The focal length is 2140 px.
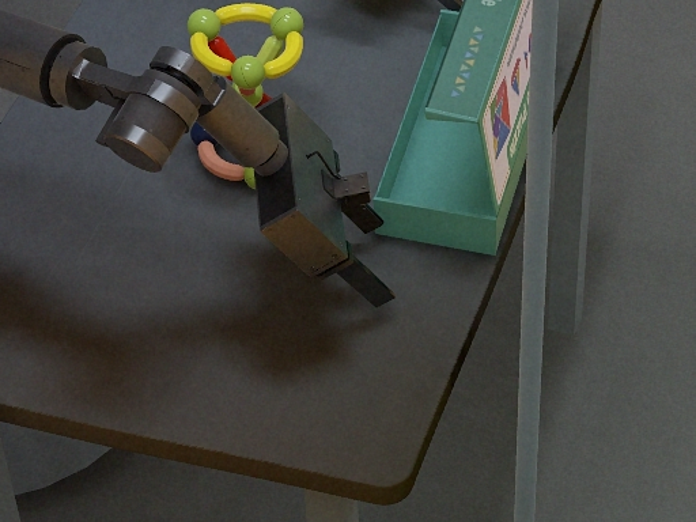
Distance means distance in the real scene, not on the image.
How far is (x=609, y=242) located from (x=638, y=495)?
1.564 feet

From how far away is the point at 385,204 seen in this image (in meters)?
2.169

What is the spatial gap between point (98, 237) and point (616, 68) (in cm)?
147.7

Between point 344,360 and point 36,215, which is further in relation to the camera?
point 36,215

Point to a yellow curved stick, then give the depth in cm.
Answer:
(288, 63), 216.0 cm

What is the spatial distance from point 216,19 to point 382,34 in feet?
0.962

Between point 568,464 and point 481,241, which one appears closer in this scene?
point 481,241

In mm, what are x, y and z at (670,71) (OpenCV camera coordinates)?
(525, -308, 3480)

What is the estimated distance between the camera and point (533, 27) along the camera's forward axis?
1324 millimetres

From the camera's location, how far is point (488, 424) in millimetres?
2980

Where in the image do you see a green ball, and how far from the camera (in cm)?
[242,75], 213.4 cm

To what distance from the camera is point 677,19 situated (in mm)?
3569

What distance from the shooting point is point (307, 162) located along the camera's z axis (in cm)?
205.0

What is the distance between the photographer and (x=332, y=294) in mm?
2151

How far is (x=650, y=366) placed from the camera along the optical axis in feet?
9.988

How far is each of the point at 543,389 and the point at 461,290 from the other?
901mm

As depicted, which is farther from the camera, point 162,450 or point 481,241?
point 481,241

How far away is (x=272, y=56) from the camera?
2.208m

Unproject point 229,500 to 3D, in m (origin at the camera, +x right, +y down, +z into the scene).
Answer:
(-0.161, 0.326, 2.904)
